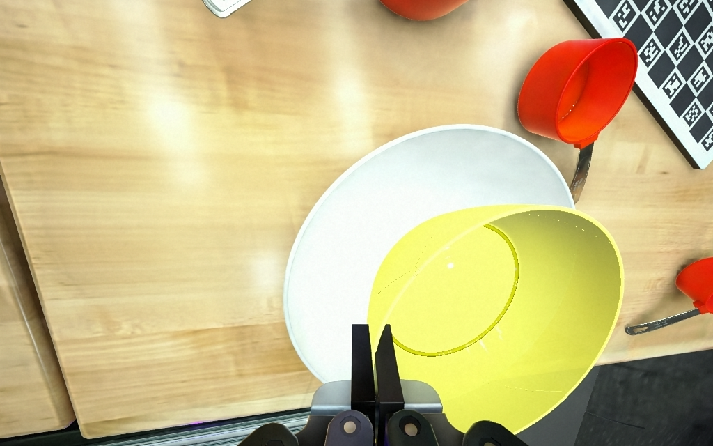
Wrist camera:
- foreground pick, the surface at (691, 237) vs the surface at (345, 206): the surface at (345, 206)
- the surface at (163, 39) distance to camera: 16 centimeters
- nearest to cam (the surface at (174, 60)|the small red measuring cup at (701, 283)): the surface at (174, 60)
- the surface at (143, 199) vs the surface at (649, 277) nearer: the surface at (143, 199)
